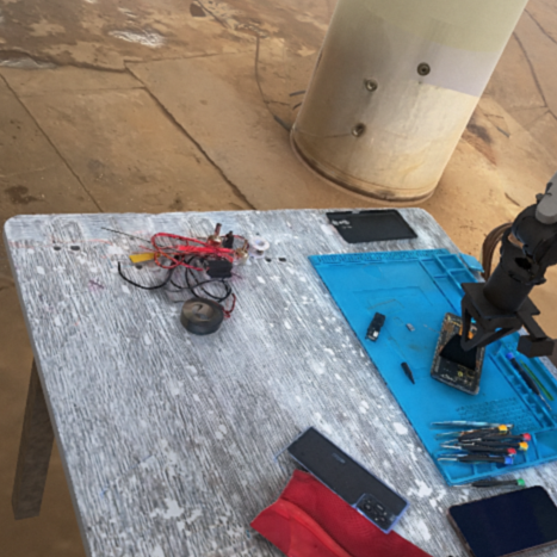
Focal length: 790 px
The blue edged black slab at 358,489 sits 1.00 m from the camera.
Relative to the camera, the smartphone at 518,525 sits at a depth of 1.03 m.
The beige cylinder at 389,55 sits 2.54 m from the camera.
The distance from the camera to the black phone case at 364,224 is 1.47 m.
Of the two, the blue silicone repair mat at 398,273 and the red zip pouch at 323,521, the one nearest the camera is the red zip pouch.
